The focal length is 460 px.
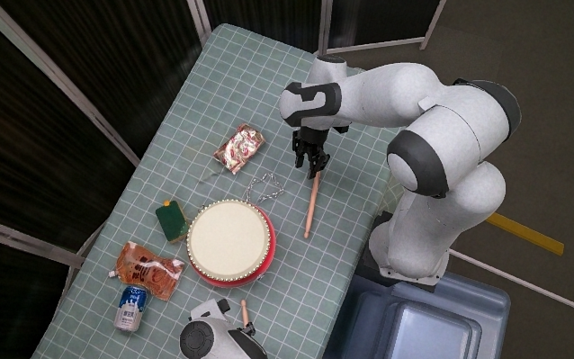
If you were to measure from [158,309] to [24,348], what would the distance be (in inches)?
32.80

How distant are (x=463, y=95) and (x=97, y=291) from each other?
1104mm

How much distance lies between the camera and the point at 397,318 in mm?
1249

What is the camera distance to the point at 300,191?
138.5cm

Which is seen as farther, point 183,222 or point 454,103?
point 183,222

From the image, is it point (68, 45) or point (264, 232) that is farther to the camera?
point (68, 45)

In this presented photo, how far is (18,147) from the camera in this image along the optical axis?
135.0cm

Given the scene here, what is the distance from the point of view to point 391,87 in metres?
0.725

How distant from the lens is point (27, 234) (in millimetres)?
1616

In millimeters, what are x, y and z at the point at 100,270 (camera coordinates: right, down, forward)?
(-535, 260, 1329)

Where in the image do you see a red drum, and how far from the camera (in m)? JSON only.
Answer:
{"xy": [237, 245], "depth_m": 1.204}

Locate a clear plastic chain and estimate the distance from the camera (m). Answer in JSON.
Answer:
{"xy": [267, 197], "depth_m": 1.371}

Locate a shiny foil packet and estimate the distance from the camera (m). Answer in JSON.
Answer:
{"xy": [247, 141], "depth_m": 1.399}

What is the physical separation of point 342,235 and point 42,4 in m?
1.004

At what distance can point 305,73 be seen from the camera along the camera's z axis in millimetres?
1504

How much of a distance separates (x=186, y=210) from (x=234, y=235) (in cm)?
23.5

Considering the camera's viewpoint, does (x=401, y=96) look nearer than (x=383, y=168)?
Yes

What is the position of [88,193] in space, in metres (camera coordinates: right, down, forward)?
(-0.768, 0.056, 1.795)

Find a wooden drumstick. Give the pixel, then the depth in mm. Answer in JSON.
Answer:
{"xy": [310, 211], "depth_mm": 1347}

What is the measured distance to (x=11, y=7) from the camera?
1138 mm

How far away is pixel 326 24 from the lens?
6.736 ft

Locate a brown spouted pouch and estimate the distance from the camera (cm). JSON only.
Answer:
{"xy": [168, 271], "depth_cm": 130.2}
